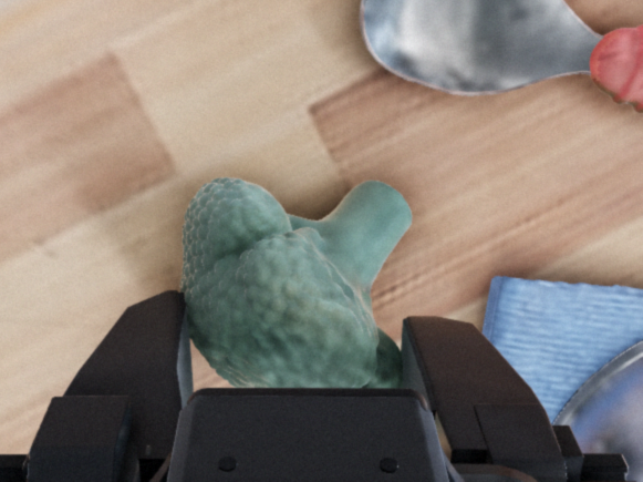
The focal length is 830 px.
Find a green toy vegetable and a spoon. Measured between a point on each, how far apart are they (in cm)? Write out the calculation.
Green toy vegetable: pixel (239, 246), depth ≈ 15.1 cm
Spoon: pixel (511, 20), depth ≈ 17.6 cm
Offset in the image plane ≈ 7.4 cm
Depth offset = 17.6 - 15.1 = 2.5 cm
Distance = √(offset in the image plane² + depth offset²) = √(7.4² + 2.5²) = 7.8 cm
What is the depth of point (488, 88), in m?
0.18
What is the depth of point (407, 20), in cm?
17.2
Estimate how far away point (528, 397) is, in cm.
13.1
